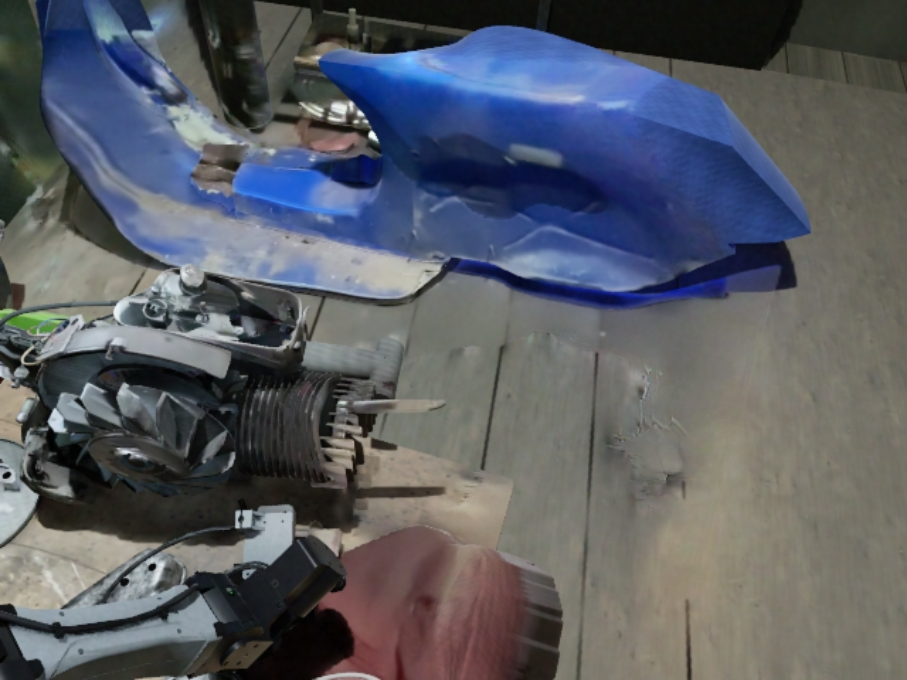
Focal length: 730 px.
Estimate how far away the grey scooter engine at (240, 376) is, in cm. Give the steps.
Actual size ≈ 42.7 cm
Edges: (31, 390), (399, 367)
Size in pixels = √((399 − 31)² + (390 − 367)²) = 369 px
Distance = focal length × actual size ÷ size in pixels = 730 × 42.7 ÷ 369 = 84.5 cm
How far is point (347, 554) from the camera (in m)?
0.941
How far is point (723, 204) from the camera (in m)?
1.465
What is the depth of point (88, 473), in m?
0.895
